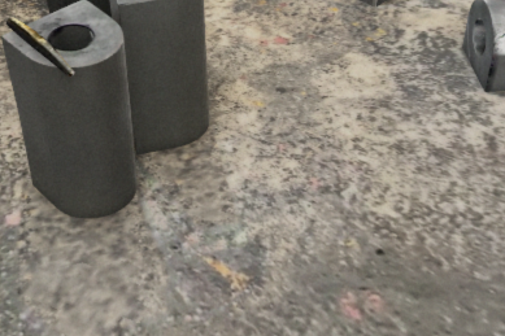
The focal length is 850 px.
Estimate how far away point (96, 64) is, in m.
1.122
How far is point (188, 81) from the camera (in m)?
1.354
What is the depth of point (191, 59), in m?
1.332
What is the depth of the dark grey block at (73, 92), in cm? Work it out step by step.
True span ~ 32.0 cm
Edge pixels: (56, 10), (101, 217)
Apparent span = sqrt((101 - 56)**2 + (217 - 10)**2) = 212 px
Depth = focal length * true span / apparent span = 850 * 32.0 / 212 = 128.3 cm
